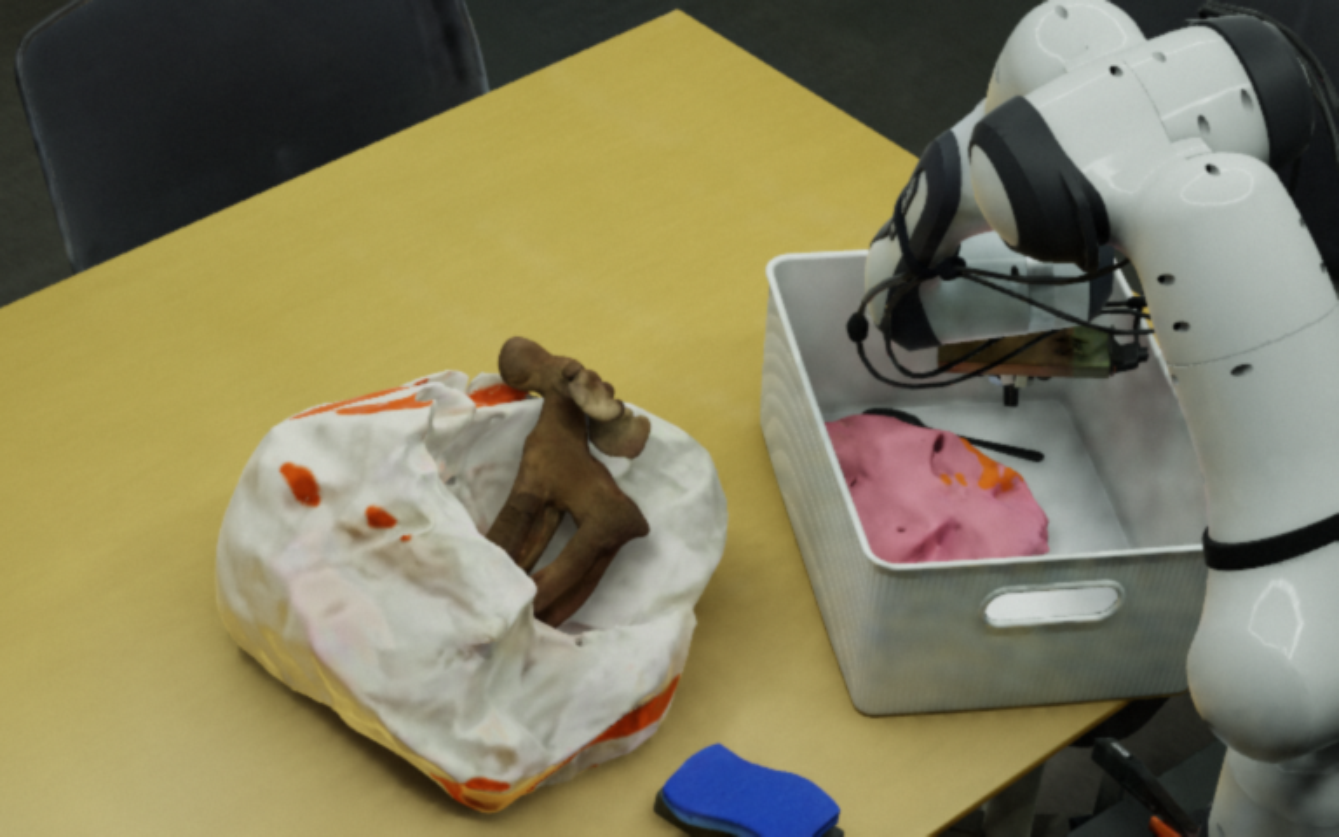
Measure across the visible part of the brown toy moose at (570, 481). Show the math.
Actual size ≈ 19.3 cm
Opposite edges: (560, 624), (580, 363)
Size in the image = √((580 - 560)² + (624 - 363)²) = 262 px
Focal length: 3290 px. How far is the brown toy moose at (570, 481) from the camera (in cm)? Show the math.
Depth = focal length × actual size / size in the image = 3290 × 19.3 / 262 = 242.4 cm
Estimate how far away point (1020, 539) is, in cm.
257.3
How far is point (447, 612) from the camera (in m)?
2.28
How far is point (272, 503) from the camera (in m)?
2.35
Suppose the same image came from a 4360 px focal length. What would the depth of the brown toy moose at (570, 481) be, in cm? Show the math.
Depth = focal length × actual size / size in the image = 4360 × 19.3 / 262 = 321.2 cm
